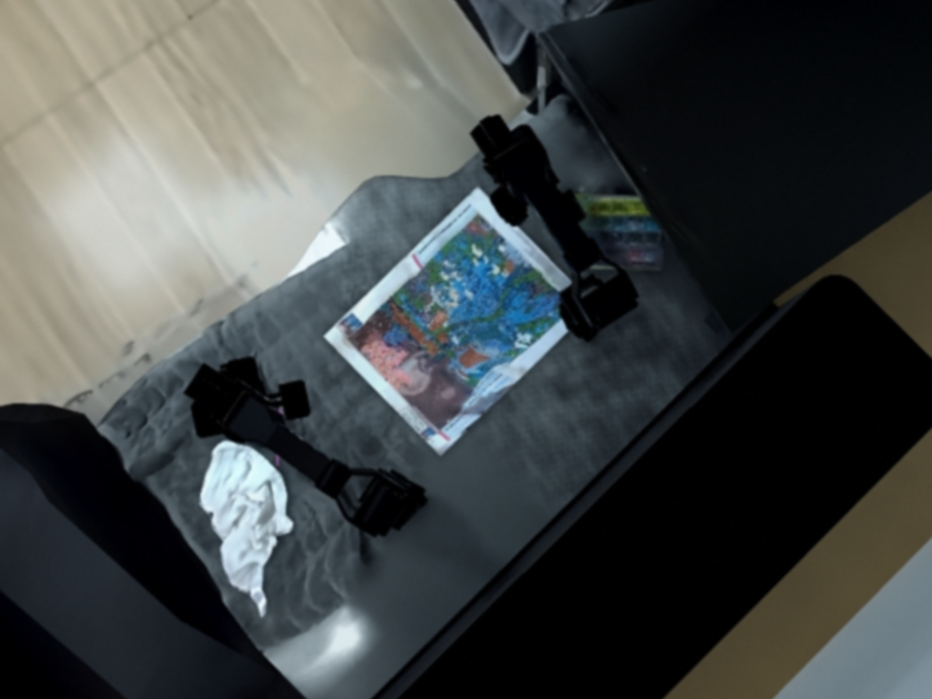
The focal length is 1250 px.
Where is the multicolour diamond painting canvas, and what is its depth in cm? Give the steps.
Position in the image: (459, 276)
Edge pixels: (381, 396), (535, 245)
Size in pixels = sqrt((535 - 381)^2 + (396 - 245)^2) = 216 px
True size: about 38.6 cm
Distance = focal length * true size / size in pixels = 1250 * 38.6 / 216 = 223.4 cm
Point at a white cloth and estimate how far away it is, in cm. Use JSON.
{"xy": [246, 491], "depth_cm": 220.9}
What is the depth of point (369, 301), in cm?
224.3
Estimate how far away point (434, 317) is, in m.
2.24
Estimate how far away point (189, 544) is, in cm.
220.9
